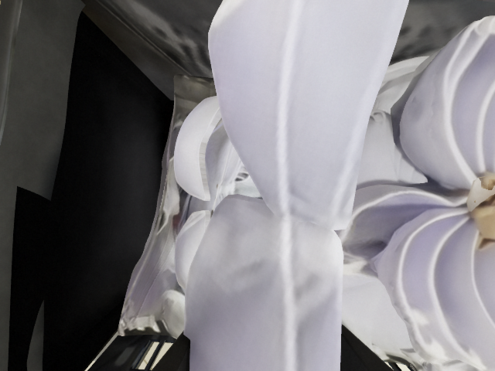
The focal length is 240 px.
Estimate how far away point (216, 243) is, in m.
0.076
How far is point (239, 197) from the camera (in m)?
0.079
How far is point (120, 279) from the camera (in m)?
0.308
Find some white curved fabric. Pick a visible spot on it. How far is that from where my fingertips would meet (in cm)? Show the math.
Where the fingertips would meet: pixel (265, 337), depth ≈ 8.5 cm
White curved fabric: pixel (196, 186), depth ≈ 24.3 cm
Ahead = object depth − fingertip depth = 24.3 − 8.5 = 15.8 cm
Right of the fingertips ≈ -5.7 cm
Down from the fingertips ≈ -5.2 cm
Straight-line distance = √(ahead² + right² + down²) = √(15.8² + (-5.7)² + (-5.2)²) = 17.6 cm
